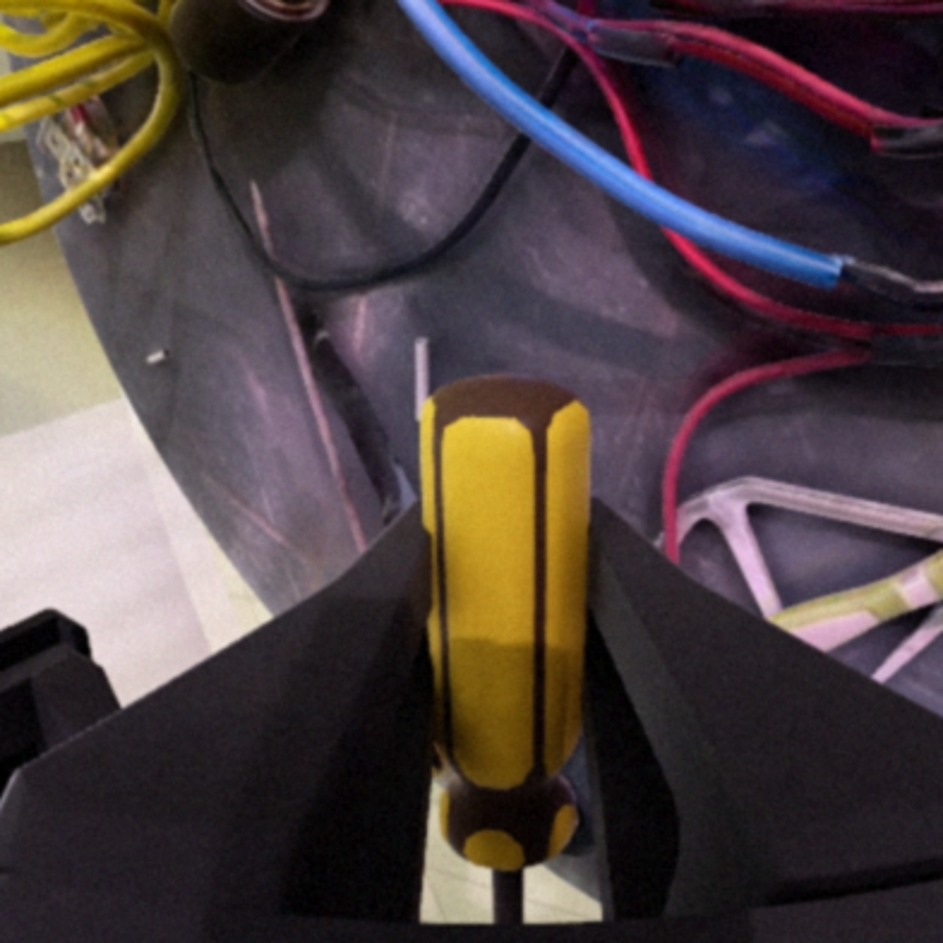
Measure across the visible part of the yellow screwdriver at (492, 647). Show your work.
Real size: about 1.8 cm
Edge pixels: (429, 647), (582, 647)
Size in the image = 582 - 429 = 153 px
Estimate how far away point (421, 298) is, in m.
0.274
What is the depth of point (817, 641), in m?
0.203
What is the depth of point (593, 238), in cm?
23.0
